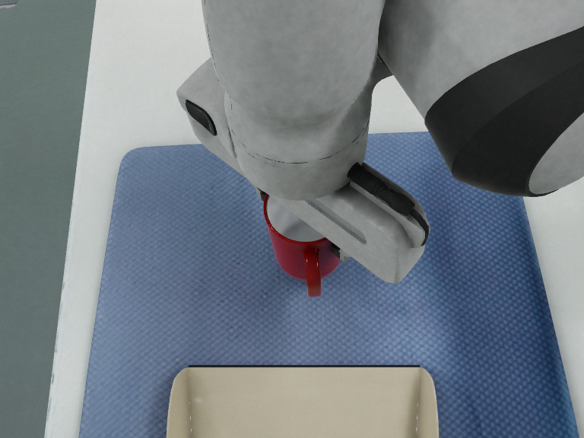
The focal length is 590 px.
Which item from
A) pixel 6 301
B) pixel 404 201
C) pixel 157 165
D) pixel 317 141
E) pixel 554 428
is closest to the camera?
pixel 317 141

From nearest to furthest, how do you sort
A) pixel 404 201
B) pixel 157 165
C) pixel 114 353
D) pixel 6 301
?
pixel 404 201 < pixel 114 353 < pixel 157 165 < pixel 6 301

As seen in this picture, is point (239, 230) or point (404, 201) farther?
point (239, 230)

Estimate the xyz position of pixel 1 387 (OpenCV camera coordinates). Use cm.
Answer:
(-63.5, 36.9, 129.6)

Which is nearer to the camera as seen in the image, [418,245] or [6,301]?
[418,245]

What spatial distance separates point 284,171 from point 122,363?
0.307 meters

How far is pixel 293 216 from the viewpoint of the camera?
0.555m

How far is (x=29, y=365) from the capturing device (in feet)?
4.311

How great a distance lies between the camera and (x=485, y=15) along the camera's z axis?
255mm

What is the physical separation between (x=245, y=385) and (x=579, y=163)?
369 mm

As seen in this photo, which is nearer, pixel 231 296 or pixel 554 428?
pixel 554 428

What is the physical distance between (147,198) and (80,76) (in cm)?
119.7

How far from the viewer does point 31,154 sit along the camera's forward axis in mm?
1567

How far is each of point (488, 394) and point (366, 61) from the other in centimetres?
35.8

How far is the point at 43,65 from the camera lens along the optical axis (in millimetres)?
1704

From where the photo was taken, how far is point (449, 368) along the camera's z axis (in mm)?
537

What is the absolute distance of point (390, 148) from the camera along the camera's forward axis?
0.645 metres

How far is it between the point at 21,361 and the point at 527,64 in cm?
133.9

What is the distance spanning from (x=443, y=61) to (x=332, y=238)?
19.0cm

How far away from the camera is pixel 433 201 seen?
2.012 ft

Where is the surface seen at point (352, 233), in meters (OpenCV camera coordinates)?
(0.041, 0.010, 0.405)

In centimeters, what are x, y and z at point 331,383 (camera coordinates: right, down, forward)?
(3.5, 14.9, 53.5)

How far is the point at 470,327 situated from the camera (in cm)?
55.3
